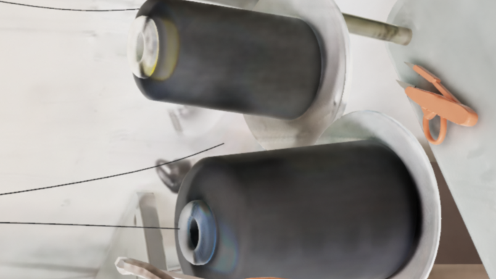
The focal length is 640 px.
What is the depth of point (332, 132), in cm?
43.9
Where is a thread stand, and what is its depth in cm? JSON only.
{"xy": [330, 114], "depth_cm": 46.5}
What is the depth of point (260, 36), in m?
0.426
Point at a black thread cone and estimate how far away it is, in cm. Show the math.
Position in the image: (187, 57)
Endpoints: (215, 109), (231, 7)
Size in the image = √((231 − 215)² + (109 − 7)²) = 103 px
True size ≈ 6.7 cm
Depth = focal length × true size ÷ size in the image = 640 × 6.7 ÷ 103 = 41.6 cm
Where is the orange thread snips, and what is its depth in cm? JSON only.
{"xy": [429, 104], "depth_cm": 59.5}
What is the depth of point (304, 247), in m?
0.333
